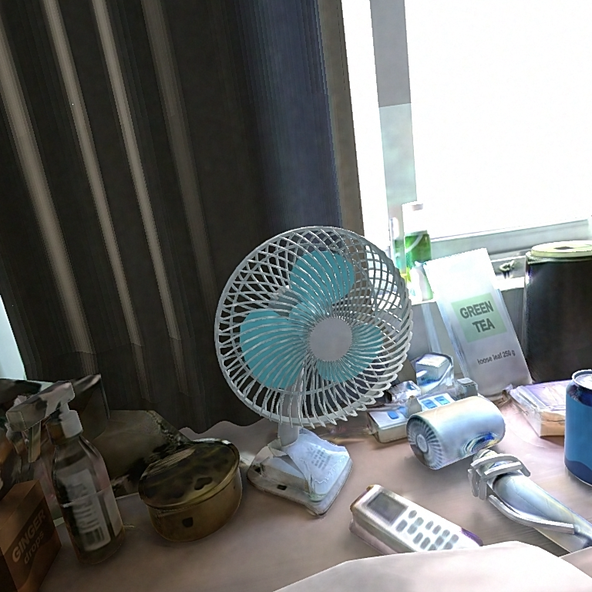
Out of the surface at (x=190, y=18) and the fan at (x=300, y=322), which one is the farther away? the surface at (x=190, y=18)
Out of the round brownish-gold container at (x=176, y=488) and the surface at (x=209, y=261), which one is the farther away? the surface at (x=209, y=261)
Out of the surface at (x=512, y=491) and the surface at (x=98, y=310), which one is the farther away? the surface at (x=98, y=310)
Out of the surface at (x=169, y=119) and the surface at (x=510, y=490), which one is the farther away? the surface at (x=169, y=119)
